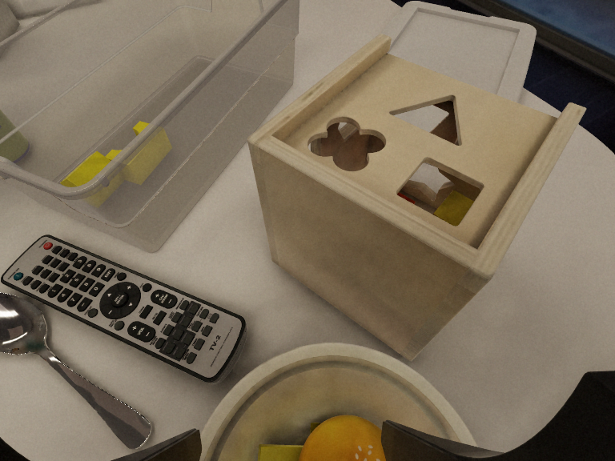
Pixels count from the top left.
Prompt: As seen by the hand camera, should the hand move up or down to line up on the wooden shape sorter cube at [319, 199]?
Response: up

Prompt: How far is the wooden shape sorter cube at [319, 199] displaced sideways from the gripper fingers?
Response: 1.6 cm to the right

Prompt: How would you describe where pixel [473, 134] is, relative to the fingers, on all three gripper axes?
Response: 11.1 cm to the right, then 10.9 cm up, then 10.5 cm forward

